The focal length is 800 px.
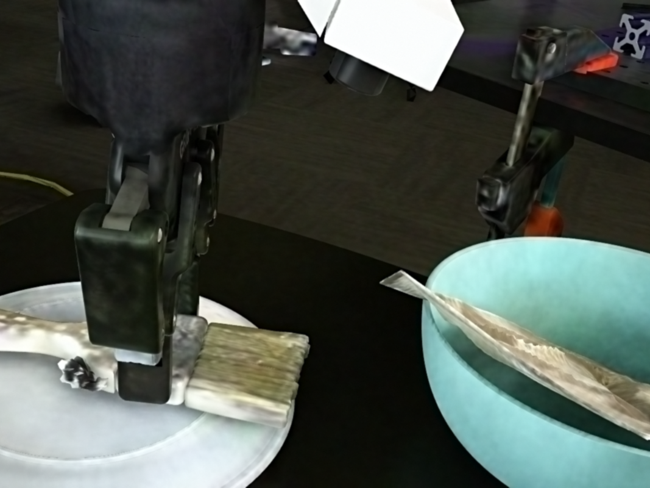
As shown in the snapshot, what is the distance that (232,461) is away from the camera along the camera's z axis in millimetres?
335

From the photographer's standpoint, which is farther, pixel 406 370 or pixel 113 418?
pixel 406 370

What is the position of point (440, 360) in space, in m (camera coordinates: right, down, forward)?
(0.046, 0.047, 0.325)

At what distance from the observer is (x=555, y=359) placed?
0.337 m

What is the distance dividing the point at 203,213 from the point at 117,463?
0.111 meters

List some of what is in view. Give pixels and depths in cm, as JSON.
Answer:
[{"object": "paint brush", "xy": [228, 371], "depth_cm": 35.6}, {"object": "crumpled beige paper", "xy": [599, 386], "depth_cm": 33.1}]

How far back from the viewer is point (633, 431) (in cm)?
23.6

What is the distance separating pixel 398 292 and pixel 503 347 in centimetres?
22.4

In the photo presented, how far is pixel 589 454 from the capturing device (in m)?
0.281

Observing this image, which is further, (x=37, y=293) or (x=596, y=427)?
(x=37, y=293)

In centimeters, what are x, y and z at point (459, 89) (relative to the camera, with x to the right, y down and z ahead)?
(8.8, -10.2, 53.5)

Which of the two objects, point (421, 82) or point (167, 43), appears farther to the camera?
point (167, 43)

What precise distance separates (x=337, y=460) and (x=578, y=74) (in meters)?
0.305

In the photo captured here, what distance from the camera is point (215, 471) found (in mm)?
328

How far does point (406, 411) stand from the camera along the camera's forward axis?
38.7 cm

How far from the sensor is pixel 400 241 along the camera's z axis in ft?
7.011

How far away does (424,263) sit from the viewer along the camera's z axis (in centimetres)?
203.9
